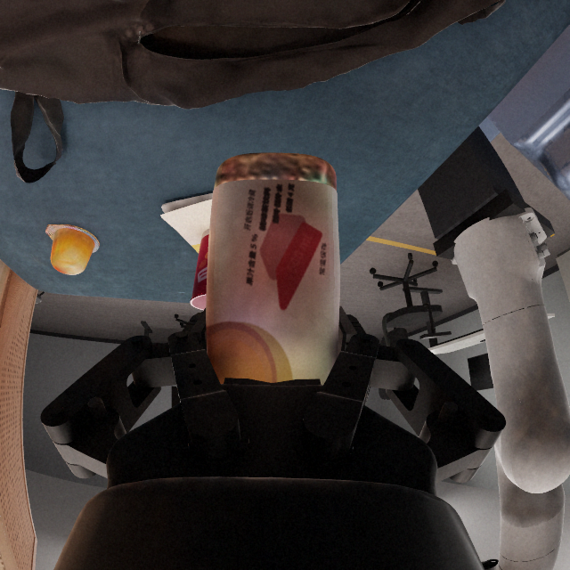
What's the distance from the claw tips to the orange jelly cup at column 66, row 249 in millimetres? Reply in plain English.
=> Around 362 mm to the orange jelly cup at column 66, row 249.
